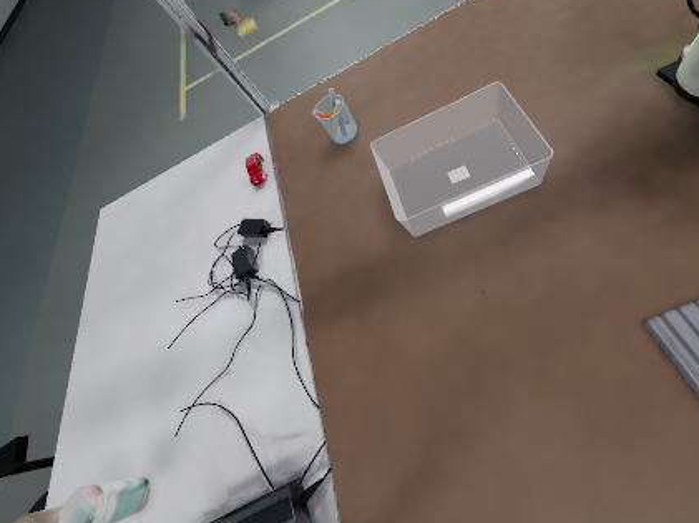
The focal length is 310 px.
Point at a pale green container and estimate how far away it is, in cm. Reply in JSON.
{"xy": [112, 505], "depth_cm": 58.5}
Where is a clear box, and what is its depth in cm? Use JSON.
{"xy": [422, 178], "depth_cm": 75.8}
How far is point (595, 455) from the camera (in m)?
0.462
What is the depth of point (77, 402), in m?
0.820
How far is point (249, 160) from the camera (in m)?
0.943
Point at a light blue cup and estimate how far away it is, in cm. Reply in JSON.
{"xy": [342, 118], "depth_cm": 83.0}
